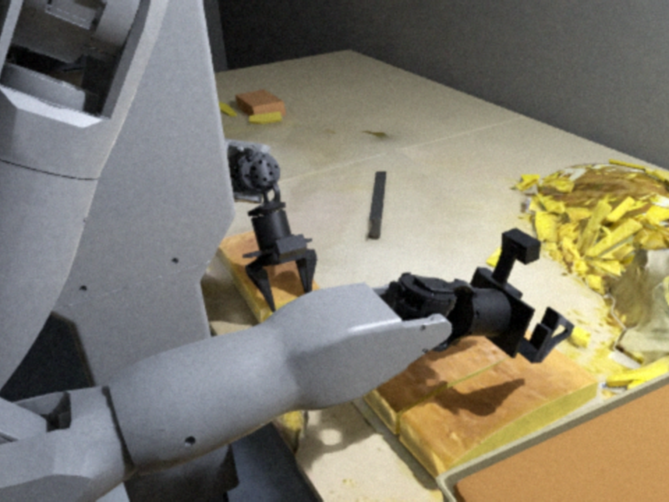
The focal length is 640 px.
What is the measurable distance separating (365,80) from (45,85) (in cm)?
187.4

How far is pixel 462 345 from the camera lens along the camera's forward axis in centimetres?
91.7

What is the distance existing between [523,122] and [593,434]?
1.487m

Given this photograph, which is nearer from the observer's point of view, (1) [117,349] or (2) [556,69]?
(1) [117,349]

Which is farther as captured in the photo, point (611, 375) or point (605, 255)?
point (605, 255)

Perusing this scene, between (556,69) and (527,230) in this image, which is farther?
(556,69)

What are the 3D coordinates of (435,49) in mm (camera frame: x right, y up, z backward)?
(342, 682, -2139)

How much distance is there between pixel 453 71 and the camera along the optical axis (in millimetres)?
2087

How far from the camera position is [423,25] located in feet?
7.095

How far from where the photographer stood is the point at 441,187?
146.4 cm

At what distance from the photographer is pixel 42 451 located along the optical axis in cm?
53.8

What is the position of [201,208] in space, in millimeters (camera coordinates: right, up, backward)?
(-157, 50, -764)

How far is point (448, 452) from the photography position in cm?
74.7

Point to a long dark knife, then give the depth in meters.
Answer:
[378, 193], 1.445 meters

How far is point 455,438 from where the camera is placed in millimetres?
761

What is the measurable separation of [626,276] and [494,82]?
3.469ft

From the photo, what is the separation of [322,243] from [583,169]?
0.635 metres

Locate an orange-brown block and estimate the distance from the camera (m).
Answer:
(264, 103), 1.939 m

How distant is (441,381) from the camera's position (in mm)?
853
